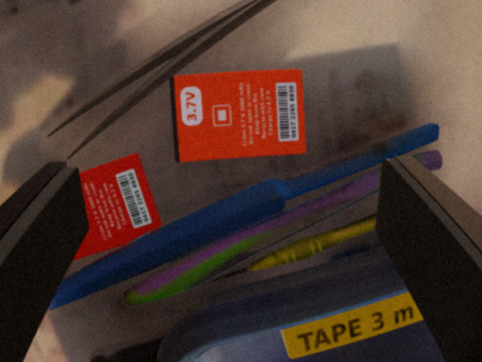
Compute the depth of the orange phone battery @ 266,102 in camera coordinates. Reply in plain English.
I'd estimate 15.6 cm.

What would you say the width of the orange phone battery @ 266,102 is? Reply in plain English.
Approximately 3.4 cm.

